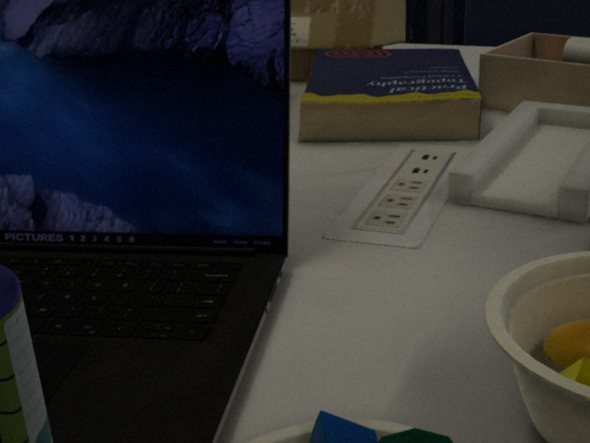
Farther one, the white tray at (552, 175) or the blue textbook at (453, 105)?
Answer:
The blue textbook
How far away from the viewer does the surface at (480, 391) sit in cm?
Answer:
~45.7 centimeters
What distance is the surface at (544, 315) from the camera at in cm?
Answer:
~46.0 centimeters
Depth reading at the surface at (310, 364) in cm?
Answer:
~49.2 centimeters
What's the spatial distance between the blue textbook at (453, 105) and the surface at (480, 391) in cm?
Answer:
~43.4 centimeters
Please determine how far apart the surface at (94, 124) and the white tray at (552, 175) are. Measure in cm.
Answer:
~38.3 centimeters
